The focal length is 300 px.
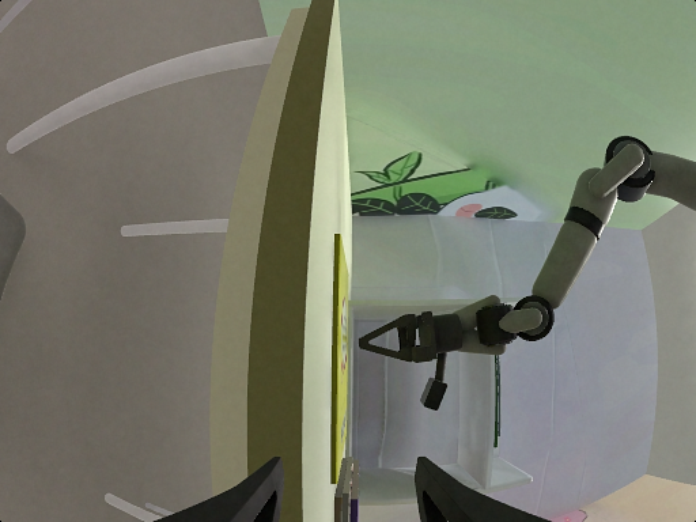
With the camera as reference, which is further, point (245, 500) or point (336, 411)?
point (336, 411)

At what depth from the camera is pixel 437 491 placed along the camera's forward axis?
0.073 metres

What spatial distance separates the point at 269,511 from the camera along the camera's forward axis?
79 mm

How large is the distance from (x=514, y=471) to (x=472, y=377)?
9.89 inches

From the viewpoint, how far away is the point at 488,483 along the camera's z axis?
0.415m

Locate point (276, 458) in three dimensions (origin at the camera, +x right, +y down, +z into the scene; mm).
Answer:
(-28, 77, 96)

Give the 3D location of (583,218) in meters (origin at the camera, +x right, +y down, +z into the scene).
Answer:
(0.325, -0.059, 0.320)

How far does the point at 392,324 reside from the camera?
1.349 feet

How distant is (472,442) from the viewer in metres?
0.523

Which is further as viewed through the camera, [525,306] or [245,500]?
[525,306]

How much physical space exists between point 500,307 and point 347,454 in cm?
36.1

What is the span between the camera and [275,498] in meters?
0.085

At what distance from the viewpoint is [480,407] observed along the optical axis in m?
0.513

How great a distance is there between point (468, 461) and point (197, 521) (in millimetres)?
685

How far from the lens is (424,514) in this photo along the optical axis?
0.260 feet

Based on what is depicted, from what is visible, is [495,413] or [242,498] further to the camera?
[495,413]

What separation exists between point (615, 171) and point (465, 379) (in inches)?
20.89
